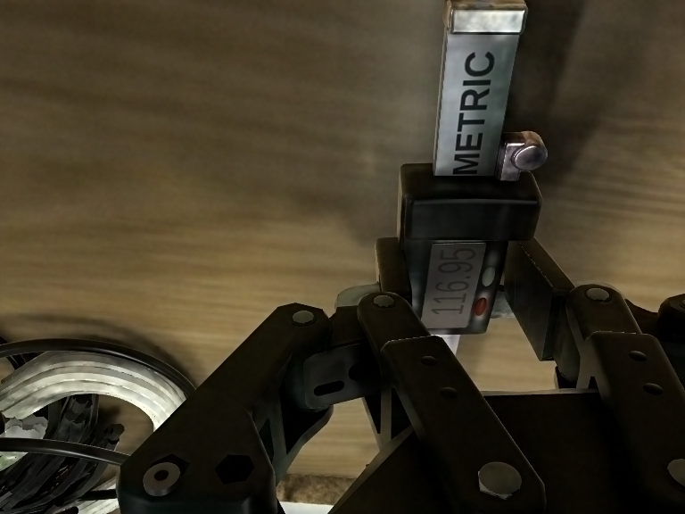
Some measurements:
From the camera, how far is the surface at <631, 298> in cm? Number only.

20.8

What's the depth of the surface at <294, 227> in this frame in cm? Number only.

18.2

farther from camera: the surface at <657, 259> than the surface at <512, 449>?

Yes.

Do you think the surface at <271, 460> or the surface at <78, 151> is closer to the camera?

surface at <271, 460>

